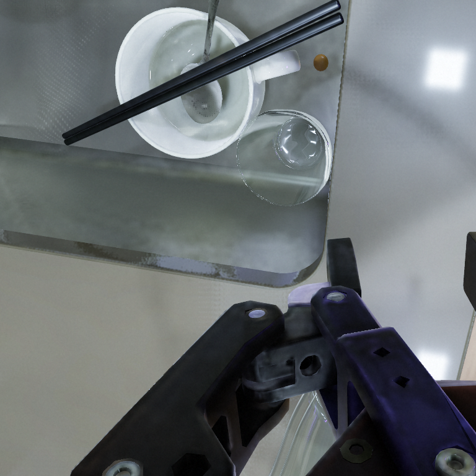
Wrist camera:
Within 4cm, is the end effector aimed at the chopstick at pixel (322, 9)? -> no
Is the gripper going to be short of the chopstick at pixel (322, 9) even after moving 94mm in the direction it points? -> yes
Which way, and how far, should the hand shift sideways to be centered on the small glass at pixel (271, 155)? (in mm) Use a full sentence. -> For the fingers to line up with the small glass at pixel (271, 155), the hand should shift 61mm to the left.
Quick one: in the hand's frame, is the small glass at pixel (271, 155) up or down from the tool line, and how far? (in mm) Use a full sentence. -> The up/down offset of the small glass at pixel (271, 155) from the tool axis, in the gripper's frame, is 34mm down.
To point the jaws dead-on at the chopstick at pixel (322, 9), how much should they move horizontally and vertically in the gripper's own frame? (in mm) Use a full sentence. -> The in-plane displacement from the gripper axis to the chopstick at pixel (322, 9) amounts to 19mm to the left and 81mm up.
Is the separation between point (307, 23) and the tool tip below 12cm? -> no
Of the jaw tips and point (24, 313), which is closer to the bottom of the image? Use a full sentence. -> Point (24, 313) is closer to the bottom edge than the jaw tips.
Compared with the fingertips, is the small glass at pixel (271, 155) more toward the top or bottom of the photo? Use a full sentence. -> The small glass at pixel (271, 155) is closer to the top edge than the fingertips.
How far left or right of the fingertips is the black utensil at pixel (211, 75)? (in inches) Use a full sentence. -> Relative to the jaws, the side-to-side position of the black utensil at pixel (211, 75) is 3.9in to the left.
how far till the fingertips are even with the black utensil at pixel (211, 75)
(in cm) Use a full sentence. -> The gripper's remaining advance to be level with the black utensil at pixel (211, 75) is 24.2cm.
